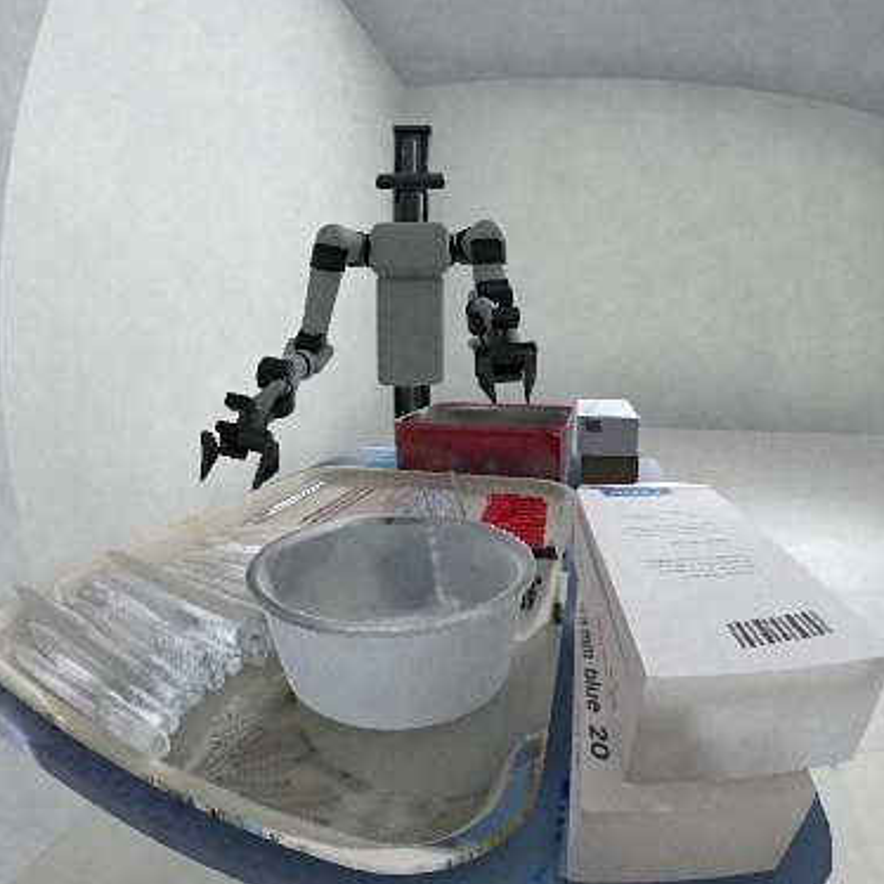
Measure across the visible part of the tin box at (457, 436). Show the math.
Real size ~ 16.8 cm
Edge pixels: (395, 433), (571, 444)
Size in pixels = sqrt((571 - 395)**2 + (444 - 433)**2) = 176 px
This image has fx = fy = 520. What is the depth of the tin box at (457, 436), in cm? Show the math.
Depth = focal length * real size / size in pixels = 520 * 16.8 / 176 = 49.6 cm
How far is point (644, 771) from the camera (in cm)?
9.9
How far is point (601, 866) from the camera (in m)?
0.098
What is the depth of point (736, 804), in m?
0.090
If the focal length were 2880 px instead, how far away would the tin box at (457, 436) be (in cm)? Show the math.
Depth = focal length * real size / size in pixels = 2880 * 16.8 / 176 = 274.9 cm
